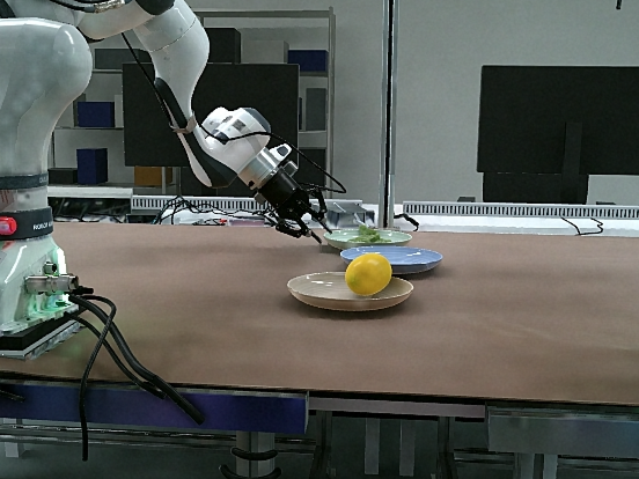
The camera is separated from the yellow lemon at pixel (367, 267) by 119.0 centimeters.
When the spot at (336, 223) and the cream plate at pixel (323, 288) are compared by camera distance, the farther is the spot at (336, 223).
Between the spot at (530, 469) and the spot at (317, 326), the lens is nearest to the spot at (530, 469).
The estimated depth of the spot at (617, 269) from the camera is 149.8 centimeters.
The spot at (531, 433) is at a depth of 78.3 centimeters.
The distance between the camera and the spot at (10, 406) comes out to 83.2 centimeters.
